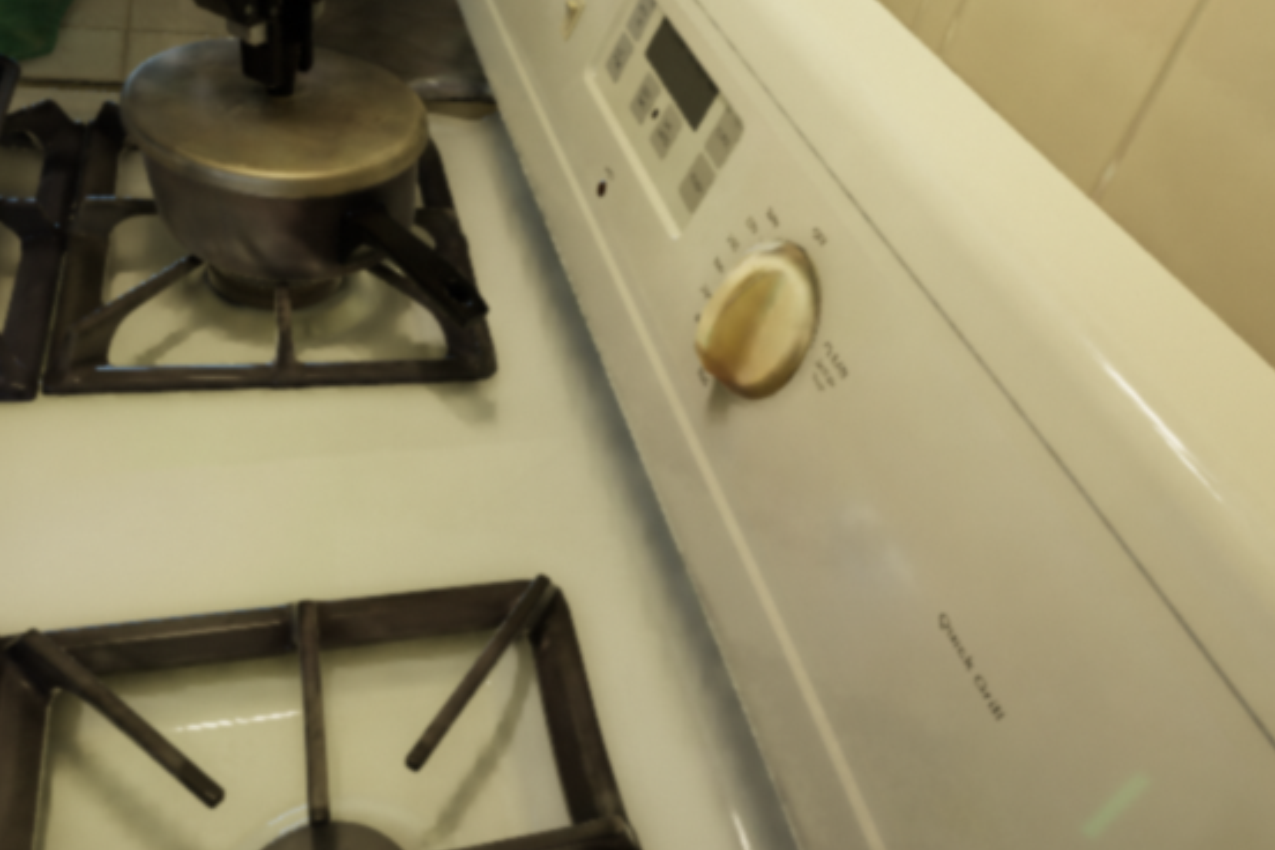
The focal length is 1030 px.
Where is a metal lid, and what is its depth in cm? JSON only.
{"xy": [370, 105], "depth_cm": 58.6}
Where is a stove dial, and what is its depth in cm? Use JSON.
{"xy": [761, 340], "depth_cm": 34.0}
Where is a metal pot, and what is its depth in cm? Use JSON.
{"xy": [206, 225], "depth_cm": 54.1}
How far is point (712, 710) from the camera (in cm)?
45.4
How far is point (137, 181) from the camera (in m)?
0.687
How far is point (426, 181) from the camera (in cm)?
72.1
